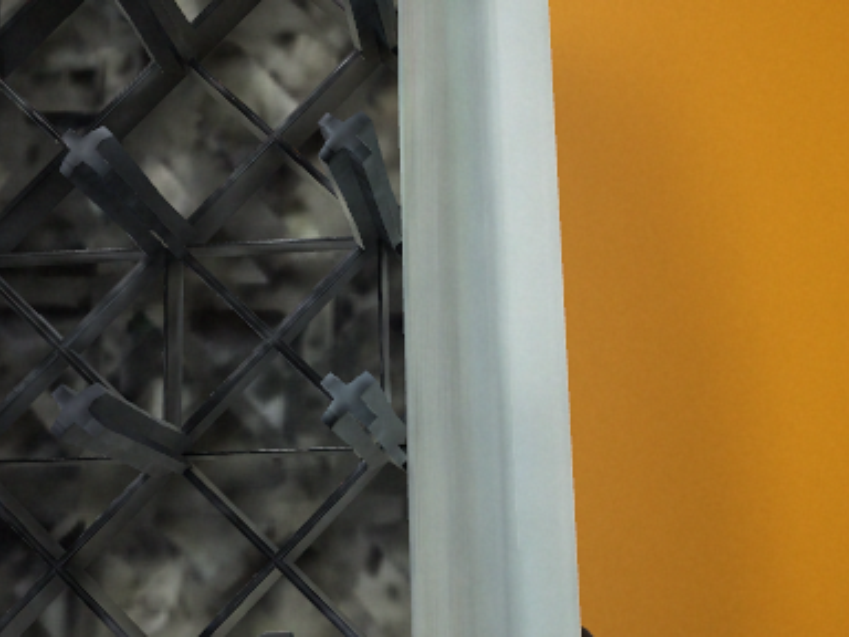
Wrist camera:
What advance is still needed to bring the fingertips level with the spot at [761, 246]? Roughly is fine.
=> approx. 7 cm
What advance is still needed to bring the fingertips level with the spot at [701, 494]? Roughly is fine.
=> approx. 7 cm
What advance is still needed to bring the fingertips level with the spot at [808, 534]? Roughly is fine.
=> approx. 4 cm
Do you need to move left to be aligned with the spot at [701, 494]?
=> nope
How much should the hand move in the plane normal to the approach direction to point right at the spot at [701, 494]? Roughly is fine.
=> right 4 cm, down 3 cm
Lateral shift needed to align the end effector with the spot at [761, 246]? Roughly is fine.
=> right 5 cm
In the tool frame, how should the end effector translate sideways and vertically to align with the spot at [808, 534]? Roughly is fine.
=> right 5 cm, down 2 cm
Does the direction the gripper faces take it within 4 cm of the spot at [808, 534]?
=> nope
